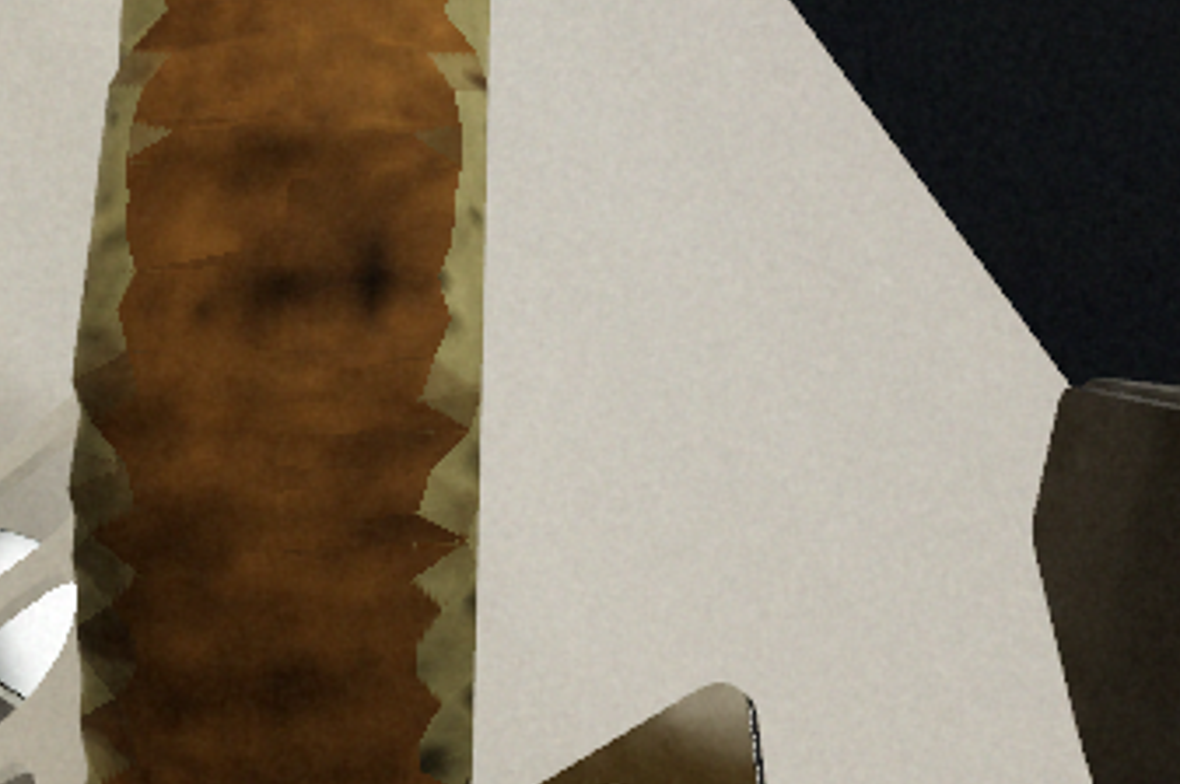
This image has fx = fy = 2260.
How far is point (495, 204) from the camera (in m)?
0.374
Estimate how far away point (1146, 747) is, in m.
0.104
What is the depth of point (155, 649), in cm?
11.3
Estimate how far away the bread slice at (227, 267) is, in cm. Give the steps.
Physical size ~ 2.0 cm
Opposite edges: (88, 264), (483, 273)
Apparent size = sqrt((483 - 88)**2 + (273 - 264)**2) = 395 px
Distance = focal length * physical size / apparent size = 2260 * 2.0 / 395 = 11.4 cm
